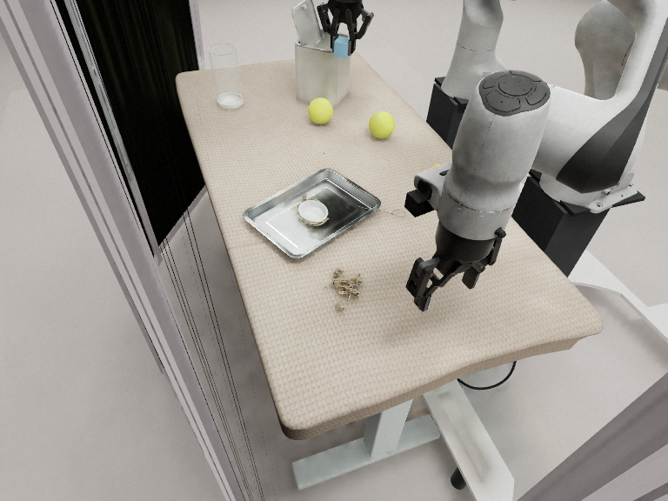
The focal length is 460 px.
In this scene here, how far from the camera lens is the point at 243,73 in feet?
4.73

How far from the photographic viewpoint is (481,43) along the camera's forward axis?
1.26 meters

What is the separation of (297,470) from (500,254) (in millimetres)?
793

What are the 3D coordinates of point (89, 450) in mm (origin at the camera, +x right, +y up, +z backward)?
(-683, -556, -1283)

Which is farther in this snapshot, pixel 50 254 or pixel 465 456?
pixel 50 254

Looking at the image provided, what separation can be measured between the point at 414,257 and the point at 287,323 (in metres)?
0.29

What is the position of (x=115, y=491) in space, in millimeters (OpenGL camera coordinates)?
(-576, -636, -1212)

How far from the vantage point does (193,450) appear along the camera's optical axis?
1.29 meters

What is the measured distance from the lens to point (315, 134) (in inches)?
47.84

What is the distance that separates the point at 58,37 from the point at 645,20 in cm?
55.6

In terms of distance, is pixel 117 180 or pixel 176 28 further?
pixel 176 28

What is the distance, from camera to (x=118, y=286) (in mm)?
1687

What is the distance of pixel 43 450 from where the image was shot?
1.28 m

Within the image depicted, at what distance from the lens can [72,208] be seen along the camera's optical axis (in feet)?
6.47

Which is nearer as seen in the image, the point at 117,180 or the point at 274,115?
the point at 117,180

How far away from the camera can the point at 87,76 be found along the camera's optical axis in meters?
1.19

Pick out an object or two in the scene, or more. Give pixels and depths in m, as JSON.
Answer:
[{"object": "silver metal tray", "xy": [342, 215], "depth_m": 0.994}, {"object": "yellow tennis ball", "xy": [320, 111], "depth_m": 1.203}, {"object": "clear cup", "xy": [221, 58], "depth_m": 1.188}, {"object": "round white container", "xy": [315, 212], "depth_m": 0.990}]

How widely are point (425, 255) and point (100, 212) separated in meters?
0.65
